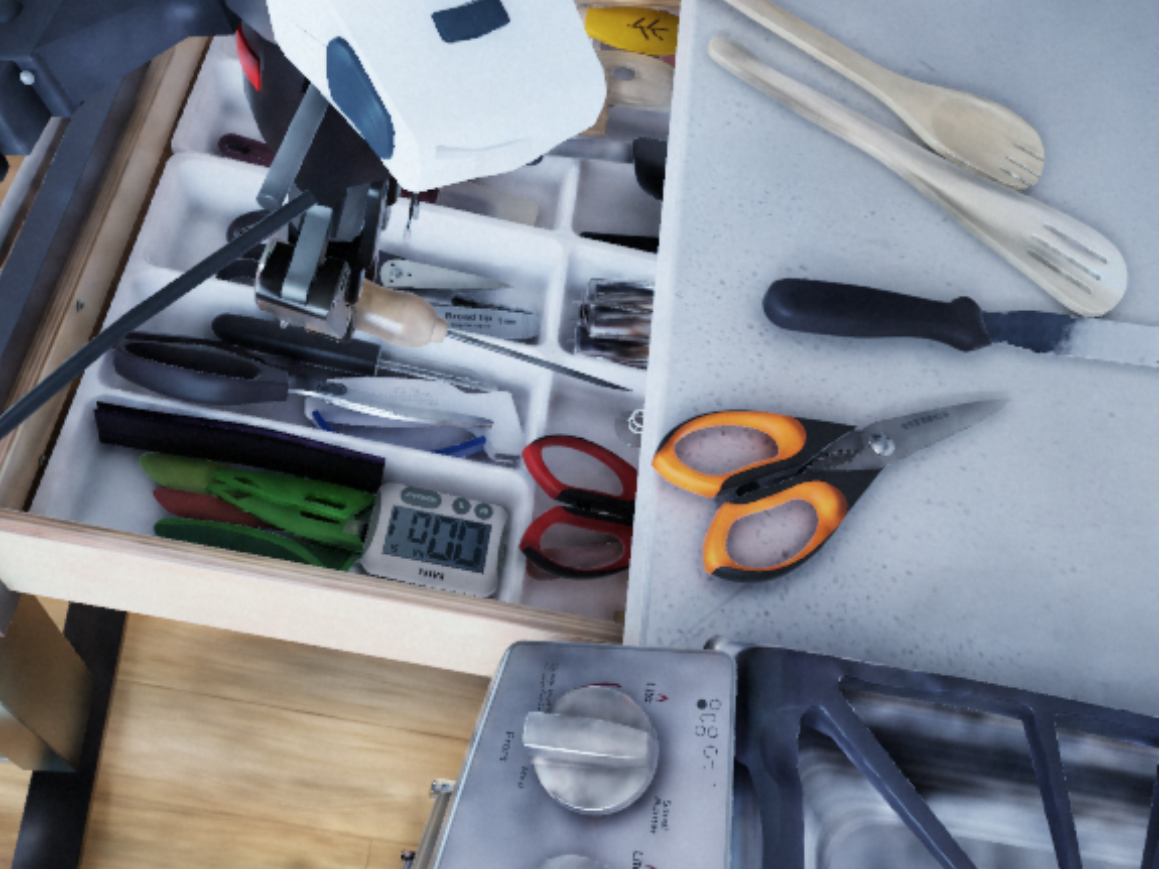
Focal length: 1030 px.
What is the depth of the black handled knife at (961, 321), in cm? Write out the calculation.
Physical size ≈ 3.2 cm
Edges: (958, 350), (964, 296)
Apparent size = √((964 − 958)² + (350 − 296)²) = 54 px
Distance from the camera = focal length × physical size ÷ apparent size = 1030 × 3.2 ÷ 54 = 61.0 cm
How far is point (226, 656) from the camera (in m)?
1.341
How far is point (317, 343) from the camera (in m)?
0.674
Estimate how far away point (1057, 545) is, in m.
0.545
